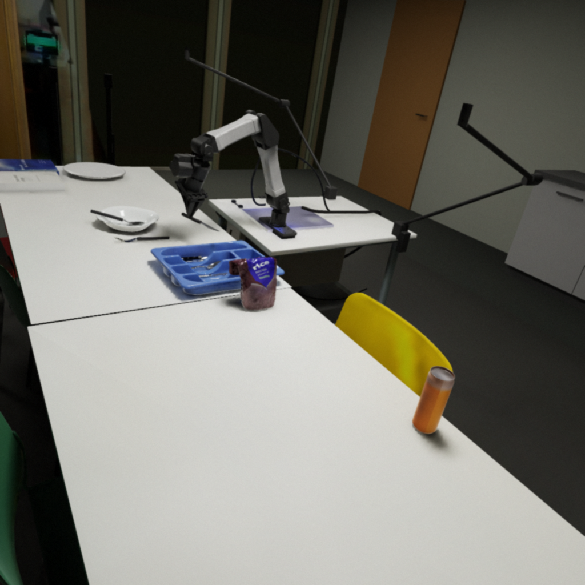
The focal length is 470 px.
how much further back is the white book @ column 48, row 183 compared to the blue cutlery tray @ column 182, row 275 Around 0.61 metres, I think.
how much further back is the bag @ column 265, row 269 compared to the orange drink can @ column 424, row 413 Around 0.36 metres, I think.
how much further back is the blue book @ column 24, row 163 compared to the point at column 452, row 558 Around 1.44 metres, I think.
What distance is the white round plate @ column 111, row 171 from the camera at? Maybe 2.40 metres.
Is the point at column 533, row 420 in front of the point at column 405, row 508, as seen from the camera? nope
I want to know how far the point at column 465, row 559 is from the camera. Estimated at 0.75 metres.
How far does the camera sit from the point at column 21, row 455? 1.02 metres from the camera.
